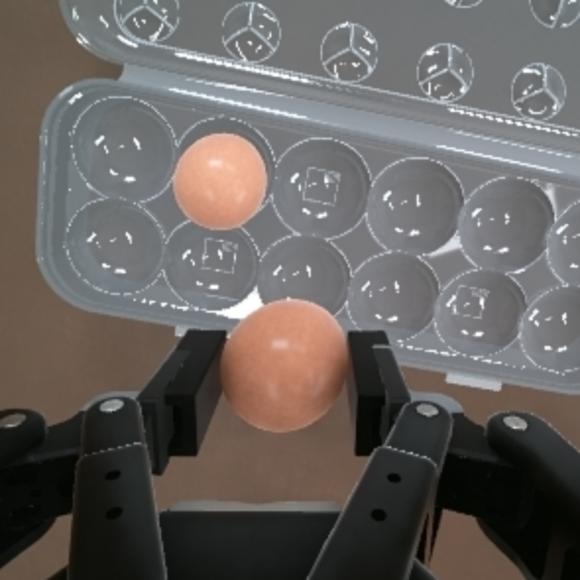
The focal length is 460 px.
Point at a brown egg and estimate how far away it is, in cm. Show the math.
Pixel: (291, 378)
Endpoints: (284, 301), (284, 432)
Size in pixels = 432 - 301 = 131 px
True size: about 4.0 cm
Distance from the camera = focal length * true size / size in pixels = 460 * 4.0 / 131 = 14.0 cm
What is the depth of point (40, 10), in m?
0.222
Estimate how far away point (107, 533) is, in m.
0.066
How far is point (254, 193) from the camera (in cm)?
20.0
